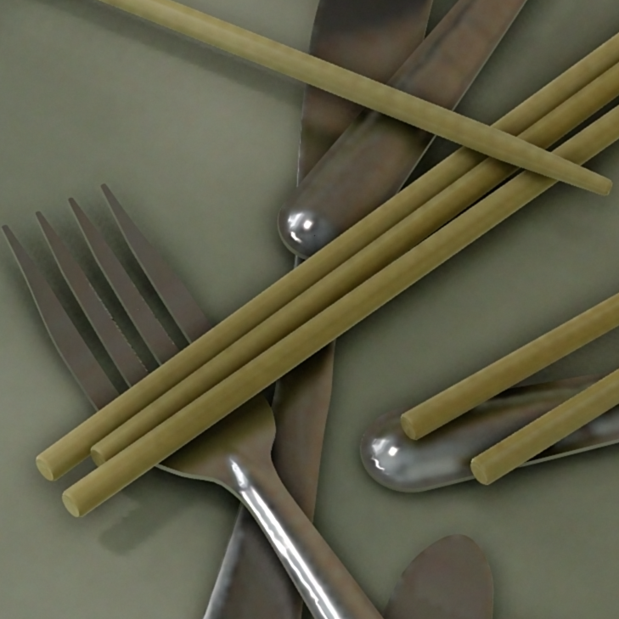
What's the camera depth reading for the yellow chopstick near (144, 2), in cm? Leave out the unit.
47
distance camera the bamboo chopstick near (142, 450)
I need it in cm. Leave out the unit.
41
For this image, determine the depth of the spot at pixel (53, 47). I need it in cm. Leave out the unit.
48
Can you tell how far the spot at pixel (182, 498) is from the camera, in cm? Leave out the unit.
42
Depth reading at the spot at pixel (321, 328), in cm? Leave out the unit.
43
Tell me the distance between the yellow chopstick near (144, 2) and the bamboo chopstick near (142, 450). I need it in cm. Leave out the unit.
10
